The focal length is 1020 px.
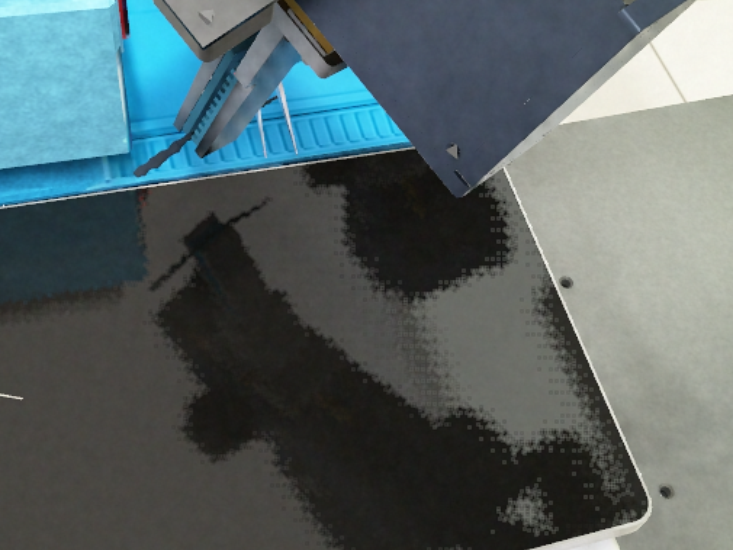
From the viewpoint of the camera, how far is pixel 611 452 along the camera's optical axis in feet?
1.123

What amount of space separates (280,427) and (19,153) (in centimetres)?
13.6

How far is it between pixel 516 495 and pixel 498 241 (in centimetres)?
10.1

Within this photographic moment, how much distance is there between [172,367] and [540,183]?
2.107 ft

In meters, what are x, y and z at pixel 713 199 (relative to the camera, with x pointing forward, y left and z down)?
(0.944, -0.326, -0.071)

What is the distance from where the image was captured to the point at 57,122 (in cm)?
35.6

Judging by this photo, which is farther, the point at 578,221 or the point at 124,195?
the point at 578,221

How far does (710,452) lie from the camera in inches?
31.54

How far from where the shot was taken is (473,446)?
1.109 ft

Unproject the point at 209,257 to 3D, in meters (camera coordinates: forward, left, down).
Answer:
(0.367, 0.056, -0.006)

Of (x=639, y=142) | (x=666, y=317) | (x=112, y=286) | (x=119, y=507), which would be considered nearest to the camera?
(x=119, y=507)

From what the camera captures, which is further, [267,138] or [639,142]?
[639,142]

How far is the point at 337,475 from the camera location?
0.328 m

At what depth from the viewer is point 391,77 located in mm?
257

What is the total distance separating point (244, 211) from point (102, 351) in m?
0.075

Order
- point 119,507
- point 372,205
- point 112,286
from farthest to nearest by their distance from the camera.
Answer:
1. point 372,205
2. point 112,286
3. point 119,507

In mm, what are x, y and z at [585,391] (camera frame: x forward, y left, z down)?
(354, -77, 41)

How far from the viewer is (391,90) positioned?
259 mm

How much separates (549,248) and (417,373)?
564mm

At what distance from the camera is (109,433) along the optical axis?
1.074 ft

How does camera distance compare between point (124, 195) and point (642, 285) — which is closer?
point (124, 195)

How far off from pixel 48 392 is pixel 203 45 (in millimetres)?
142

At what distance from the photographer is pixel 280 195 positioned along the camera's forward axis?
0.386m
